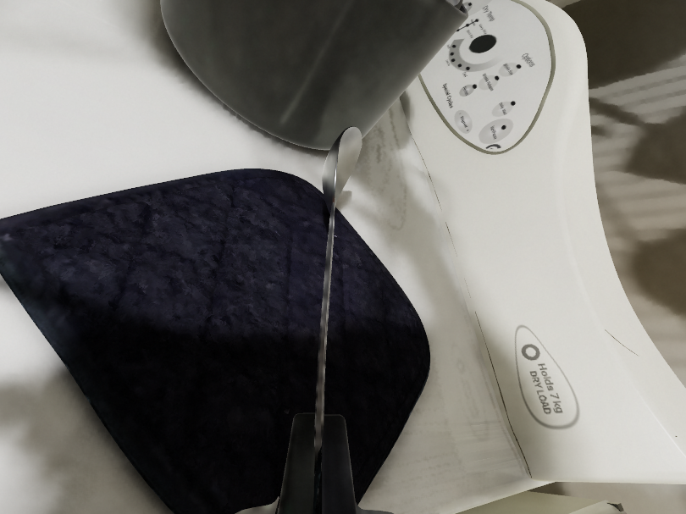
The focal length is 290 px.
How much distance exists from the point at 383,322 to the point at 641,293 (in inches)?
19.03

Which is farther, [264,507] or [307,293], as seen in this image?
[307,293]

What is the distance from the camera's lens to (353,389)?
141 mm

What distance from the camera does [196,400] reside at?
100 millimetres

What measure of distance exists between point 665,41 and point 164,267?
74.8 centimetres

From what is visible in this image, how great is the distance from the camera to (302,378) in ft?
0.41

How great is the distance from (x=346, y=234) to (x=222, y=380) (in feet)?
0.37

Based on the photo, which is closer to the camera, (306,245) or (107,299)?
(107,299)

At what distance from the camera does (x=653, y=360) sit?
23.7 cm

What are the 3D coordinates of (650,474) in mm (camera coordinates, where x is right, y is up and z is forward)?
(172, -123, 178)

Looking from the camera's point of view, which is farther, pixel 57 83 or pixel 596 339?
pixel 596 339

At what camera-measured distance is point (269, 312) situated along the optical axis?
130 mm

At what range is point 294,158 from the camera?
21.2 centimetres

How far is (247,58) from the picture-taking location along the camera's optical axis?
159 mm

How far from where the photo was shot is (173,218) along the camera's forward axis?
0.404 feet

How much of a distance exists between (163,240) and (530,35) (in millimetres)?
440

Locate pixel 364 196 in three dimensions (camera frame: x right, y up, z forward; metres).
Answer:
(0.016, 0.051, 0.244)
